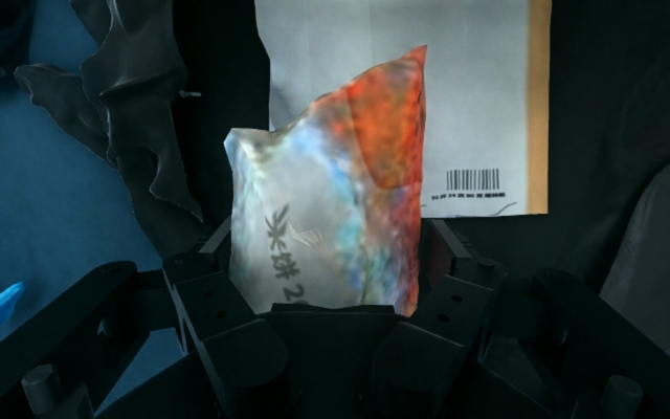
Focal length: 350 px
| further back: point (608, 233) or point (133, 333) | Point (608, 233). |
| point (266, 308) z distance from camera | 0.114 m. |
| sensor-to-point (282, 278) distance | 0.108 m. |
| point (584, 128) distance from viewpoint | 0.180 m. |
| point (608, 233) distance from point (282, 278) | 0.174 m. |
| camera-to-point (170, 69) distance | 0.190 m. |
| point (436, 277) z distance from camera | 0.129 m. |
